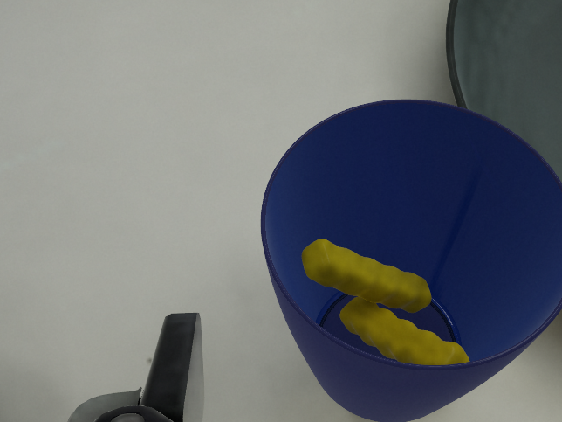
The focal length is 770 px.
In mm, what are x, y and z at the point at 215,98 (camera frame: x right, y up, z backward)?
(-27, 46, -317)

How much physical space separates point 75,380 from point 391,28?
19.7 centimetres

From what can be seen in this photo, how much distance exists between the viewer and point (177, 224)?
28.4 cm

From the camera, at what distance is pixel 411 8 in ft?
1.131

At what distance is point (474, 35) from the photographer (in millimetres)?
310

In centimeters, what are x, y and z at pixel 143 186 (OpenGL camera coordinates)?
(-5.2, 0.9, -29.3)

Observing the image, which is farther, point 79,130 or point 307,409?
point 79,130

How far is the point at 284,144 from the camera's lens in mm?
303

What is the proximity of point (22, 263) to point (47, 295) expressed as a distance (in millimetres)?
17

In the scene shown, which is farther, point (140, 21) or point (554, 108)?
point (140, 21)

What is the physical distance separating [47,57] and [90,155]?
5.9 centimetres

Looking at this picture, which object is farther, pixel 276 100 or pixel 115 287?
pixel 276 100

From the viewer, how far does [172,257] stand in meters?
0.276

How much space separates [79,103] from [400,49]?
0.137 meters

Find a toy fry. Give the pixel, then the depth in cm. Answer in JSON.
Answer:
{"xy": [409, 286], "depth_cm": 24.7}

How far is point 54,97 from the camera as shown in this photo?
318 millimetres

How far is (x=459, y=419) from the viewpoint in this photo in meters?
0.243

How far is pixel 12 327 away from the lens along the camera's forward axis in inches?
10.33
